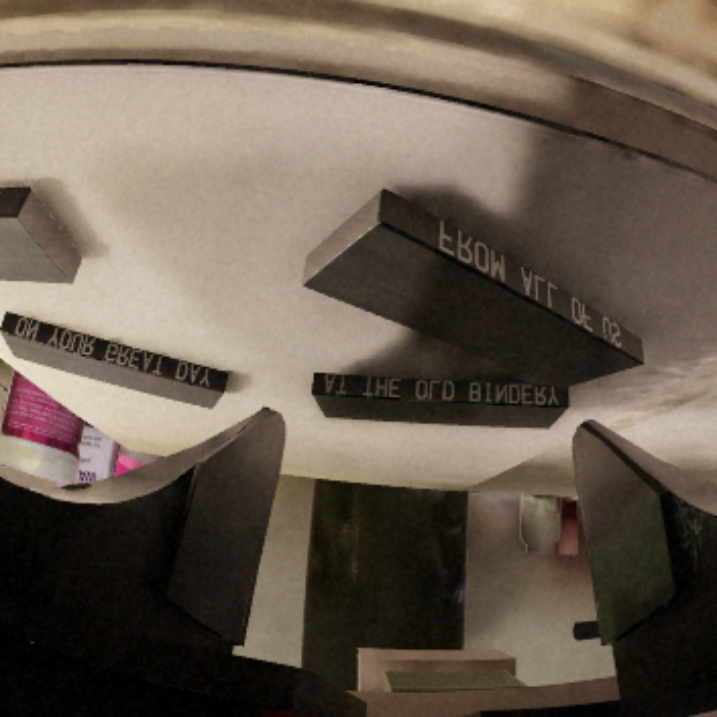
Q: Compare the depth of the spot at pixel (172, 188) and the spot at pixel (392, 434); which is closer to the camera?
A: spot at pixel (172, 188)
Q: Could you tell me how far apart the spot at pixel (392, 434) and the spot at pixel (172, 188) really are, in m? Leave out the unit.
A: 0.144
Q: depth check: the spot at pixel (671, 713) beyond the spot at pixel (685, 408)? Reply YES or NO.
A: NO
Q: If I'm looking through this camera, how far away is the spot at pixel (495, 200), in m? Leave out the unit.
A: 0.069
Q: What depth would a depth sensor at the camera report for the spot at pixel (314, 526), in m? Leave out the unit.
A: 0.458
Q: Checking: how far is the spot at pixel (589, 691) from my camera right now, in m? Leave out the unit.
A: 0.160
